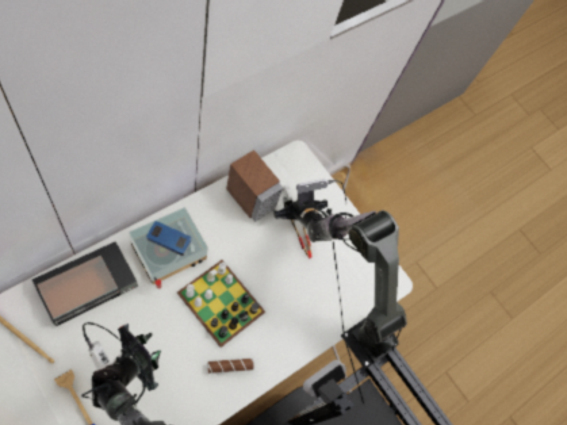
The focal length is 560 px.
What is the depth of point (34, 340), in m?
1.448
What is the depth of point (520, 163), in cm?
285.7
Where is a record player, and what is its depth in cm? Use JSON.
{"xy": [157, 260], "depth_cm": 148.3}
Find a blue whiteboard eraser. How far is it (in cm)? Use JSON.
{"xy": [169, 236], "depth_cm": 148.6}
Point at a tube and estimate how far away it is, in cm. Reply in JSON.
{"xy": [233, 364], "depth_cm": 147.4}
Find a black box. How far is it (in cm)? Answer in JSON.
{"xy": [71, 301], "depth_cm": 145.3}
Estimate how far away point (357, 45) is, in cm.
157.1
